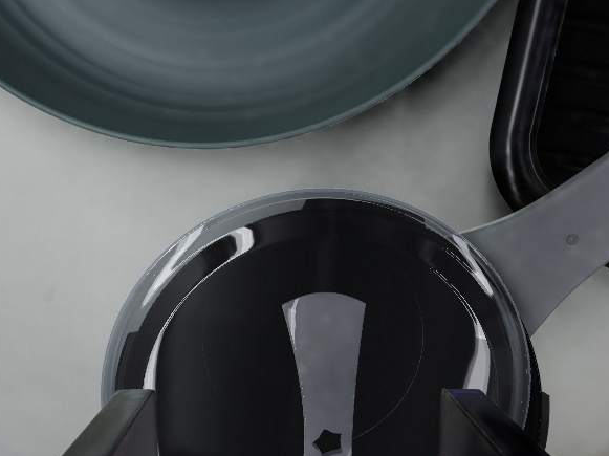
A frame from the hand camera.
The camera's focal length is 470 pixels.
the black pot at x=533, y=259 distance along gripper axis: 4.0 centimeters.
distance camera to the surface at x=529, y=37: 16.0 centimeters.
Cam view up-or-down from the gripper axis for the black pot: Up.
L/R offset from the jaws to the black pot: Right 6.6 centimeters.
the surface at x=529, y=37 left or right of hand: Right.
